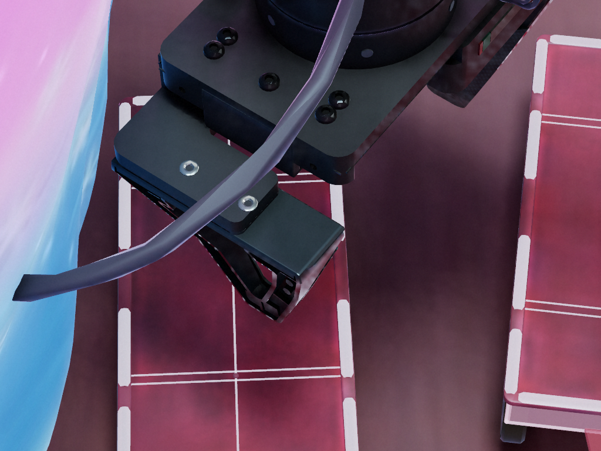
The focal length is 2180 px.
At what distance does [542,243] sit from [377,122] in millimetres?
157

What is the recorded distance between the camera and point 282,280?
64.4cm

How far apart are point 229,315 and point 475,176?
0.425 ft

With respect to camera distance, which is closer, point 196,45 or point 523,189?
point 196,45

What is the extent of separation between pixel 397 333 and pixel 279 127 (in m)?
0.276

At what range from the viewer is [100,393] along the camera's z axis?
745 mm

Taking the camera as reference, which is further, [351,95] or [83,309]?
[83,309]

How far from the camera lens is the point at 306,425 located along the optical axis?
2.256 ft

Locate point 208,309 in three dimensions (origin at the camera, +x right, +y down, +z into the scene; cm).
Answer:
(-3.0, 2.7, 71.1)

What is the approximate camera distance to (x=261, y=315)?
2.330 ft

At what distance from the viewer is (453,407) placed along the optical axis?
2.433ft

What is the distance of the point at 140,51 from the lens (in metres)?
0.827

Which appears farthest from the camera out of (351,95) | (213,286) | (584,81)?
(584,81)

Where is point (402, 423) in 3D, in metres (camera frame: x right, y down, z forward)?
(0.035, 0.067, 0.738)

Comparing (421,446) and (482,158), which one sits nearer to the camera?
(421,446)

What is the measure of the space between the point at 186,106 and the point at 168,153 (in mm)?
17

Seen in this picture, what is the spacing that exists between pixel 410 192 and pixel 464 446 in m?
0.104

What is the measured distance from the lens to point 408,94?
591 millimetres

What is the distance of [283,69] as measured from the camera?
1.952ft

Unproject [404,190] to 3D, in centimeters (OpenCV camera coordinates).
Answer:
(3.8, -1.3, 79.1)

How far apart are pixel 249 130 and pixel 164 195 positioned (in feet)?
0.103

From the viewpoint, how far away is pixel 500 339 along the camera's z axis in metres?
0.756

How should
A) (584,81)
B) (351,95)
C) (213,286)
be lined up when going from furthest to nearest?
(584,81), (213,286), (351,95)
